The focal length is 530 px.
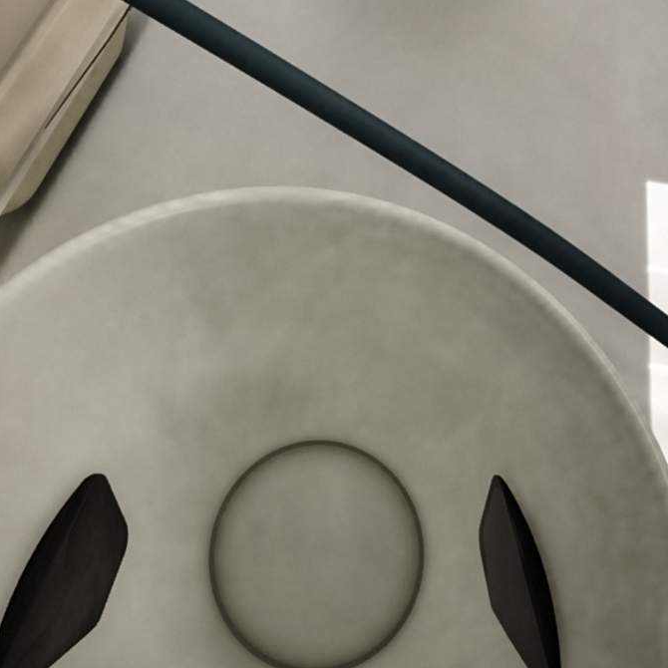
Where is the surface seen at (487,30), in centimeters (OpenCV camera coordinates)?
(6.9, -13.7, 23.3)

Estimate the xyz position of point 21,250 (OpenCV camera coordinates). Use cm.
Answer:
(-11.5, -3.1, 19.9)

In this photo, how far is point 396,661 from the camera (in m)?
0.13

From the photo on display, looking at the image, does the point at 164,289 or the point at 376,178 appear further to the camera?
the point at 376,178

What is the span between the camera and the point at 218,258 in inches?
3.12

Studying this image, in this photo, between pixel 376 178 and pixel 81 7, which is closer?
pixel 81 7

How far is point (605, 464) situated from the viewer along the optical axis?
0.06 meters

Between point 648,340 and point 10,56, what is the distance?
22.0 centimetres

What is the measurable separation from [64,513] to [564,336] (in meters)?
0.08

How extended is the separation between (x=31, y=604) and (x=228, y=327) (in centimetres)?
5.0

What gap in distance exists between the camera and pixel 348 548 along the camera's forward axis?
152mm

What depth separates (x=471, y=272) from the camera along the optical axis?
68mm

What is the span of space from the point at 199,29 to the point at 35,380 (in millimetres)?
86

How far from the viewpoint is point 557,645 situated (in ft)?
0.23

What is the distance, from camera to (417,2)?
24.1cm

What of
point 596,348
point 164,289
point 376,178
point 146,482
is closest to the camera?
point 596,348

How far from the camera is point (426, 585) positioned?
0.465ft

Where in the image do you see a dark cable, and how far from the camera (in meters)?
(243, 55), 0.119 meters
